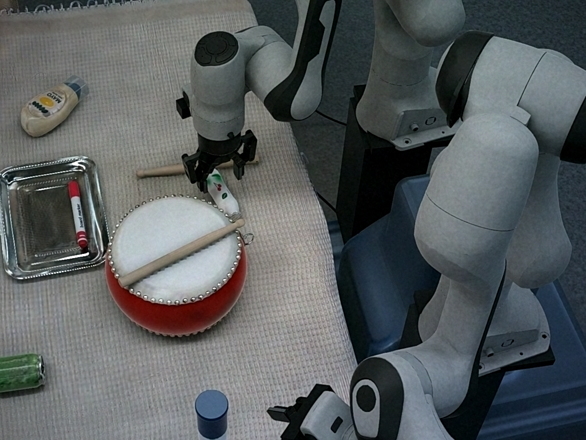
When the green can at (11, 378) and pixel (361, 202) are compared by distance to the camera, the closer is the green can at (11, 378).
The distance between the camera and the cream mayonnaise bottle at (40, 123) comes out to 6.4 feet.
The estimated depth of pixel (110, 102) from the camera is 6.7 feet.
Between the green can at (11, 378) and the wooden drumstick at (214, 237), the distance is 1.3 feet.
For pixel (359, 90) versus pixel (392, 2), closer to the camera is pixel (392, 2).
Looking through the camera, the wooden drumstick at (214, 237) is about 5.5 feet away.
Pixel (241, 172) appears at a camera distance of 6.1 feet.
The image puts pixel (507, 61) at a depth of 3.8 feet.
